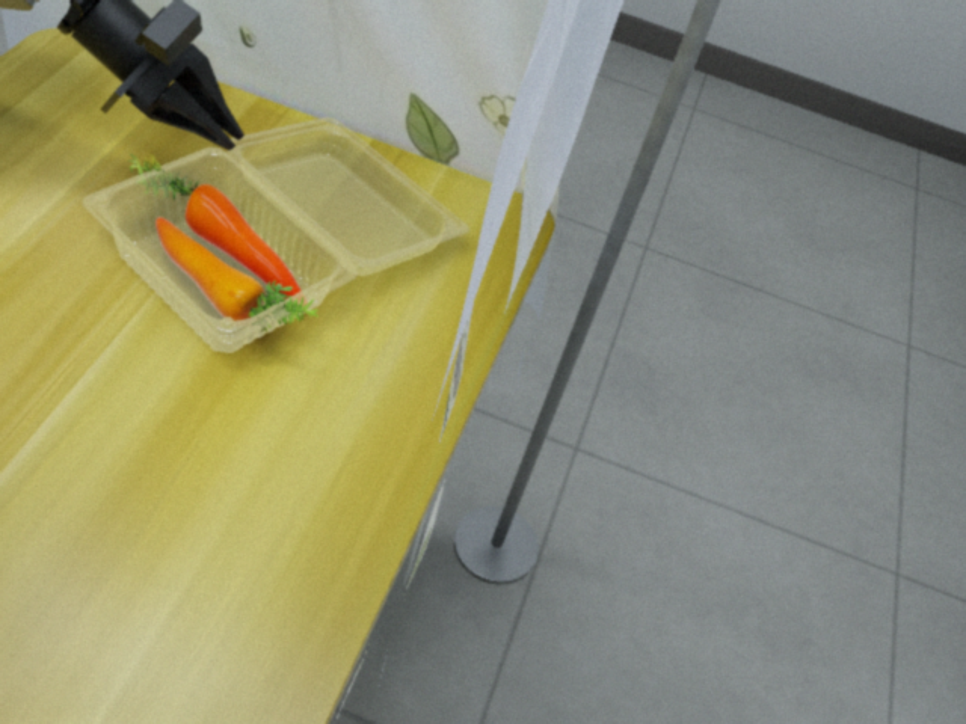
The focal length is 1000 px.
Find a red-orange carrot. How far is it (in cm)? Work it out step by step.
Pixel: (204, 204)
Edge pixels: (221, 250), (248, 223)
Apparent span = √((248 − 221)² + (250 − 223)²) = 38 px
Actual span ≈ 3.4 cm
Depth = focal length × actual span ÷ apparent span = 1000 × 3.4 ÷ 38 = 89.5 cm
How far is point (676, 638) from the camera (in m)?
1.584
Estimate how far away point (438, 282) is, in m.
0.946
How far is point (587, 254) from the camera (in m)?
2.141
